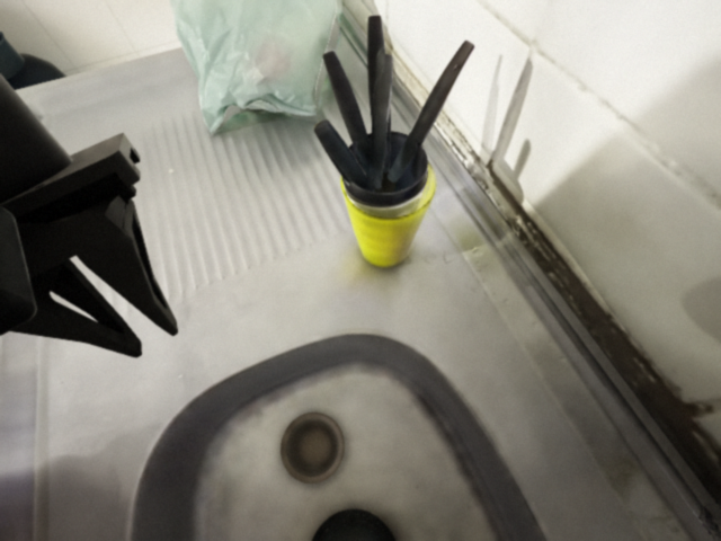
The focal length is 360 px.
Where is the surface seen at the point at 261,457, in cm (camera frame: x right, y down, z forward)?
(-11.0, 20.8, 39.8)

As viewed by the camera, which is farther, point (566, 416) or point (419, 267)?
point (419, 267)

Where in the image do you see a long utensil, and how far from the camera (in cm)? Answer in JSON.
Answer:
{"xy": [374, 36], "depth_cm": 25.0}

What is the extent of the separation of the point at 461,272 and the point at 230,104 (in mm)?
345

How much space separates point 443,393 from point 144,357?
0.299 meters

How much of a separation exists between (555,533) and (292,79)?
507 mm

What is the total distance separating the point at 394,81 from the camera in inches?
18.92

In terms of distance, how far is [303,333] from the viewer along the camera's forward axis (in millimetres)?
356

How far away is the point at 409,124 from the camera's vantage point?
454 mm

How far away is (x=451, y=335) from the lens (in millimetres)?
348

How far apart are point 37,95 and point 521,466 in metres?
0.768

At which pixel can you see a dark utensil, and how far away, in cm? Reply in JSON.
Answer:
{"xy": [384, 80], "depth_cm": 26.6}

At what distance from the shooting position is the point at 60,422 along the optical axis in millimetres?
329

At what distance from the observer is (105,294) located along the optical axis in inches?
15.28

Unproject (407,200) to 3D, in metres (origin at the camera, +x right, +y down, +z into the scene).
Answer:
(0.036, -0.054, 0.275)

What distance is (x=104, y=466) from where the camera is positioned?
0.310 meters

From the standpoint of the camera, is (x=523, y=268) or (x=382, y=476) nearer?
(x=523, y=268)

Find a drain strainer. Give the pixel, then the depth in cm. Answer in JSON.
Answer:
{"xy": [301, 442], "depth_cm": 40.3}

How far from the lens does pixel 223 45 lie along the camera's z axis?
0.432 meters

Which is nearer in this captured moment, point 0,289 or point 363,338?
point 0,289

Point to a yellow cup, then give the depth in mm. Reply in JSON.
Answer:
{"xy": [377, 247], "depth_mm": 338}
